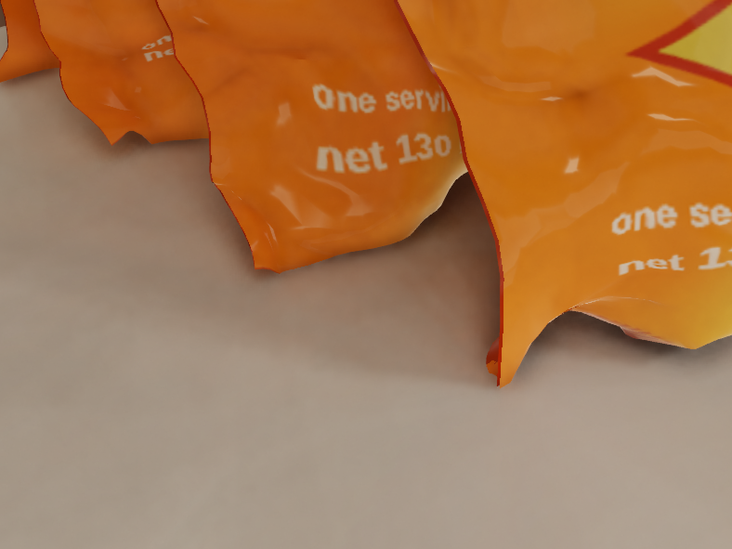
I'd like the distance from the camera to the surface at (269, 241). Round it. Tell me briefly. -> Close to 14cm.
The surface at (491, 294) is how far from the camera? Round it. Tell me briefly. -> 13cm or so.
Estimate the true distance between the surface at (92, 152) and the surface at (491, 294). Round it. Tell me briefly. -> Close to 10cm.
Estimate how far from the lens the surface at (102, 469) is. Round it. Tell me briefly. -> That's 11cm.
